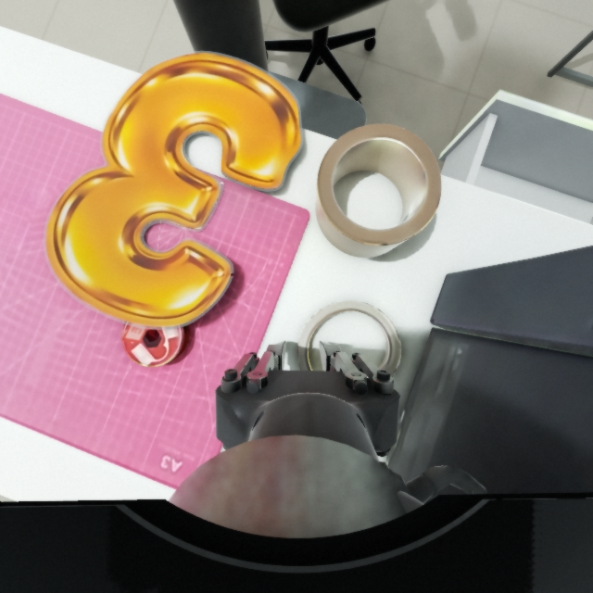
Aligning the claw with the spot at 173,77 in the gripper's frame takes 13.2 cm to the left and 27.0 cm up.
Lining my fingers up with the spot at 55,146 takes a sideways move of 25.5 cm to the left.
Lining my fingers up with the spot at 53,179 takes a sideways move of 25.5 cm to the left.
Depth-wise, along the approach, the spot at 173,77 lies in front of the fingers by 3.5 cm.
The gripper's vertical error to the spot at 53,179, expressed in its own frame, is 16.6 cm up.
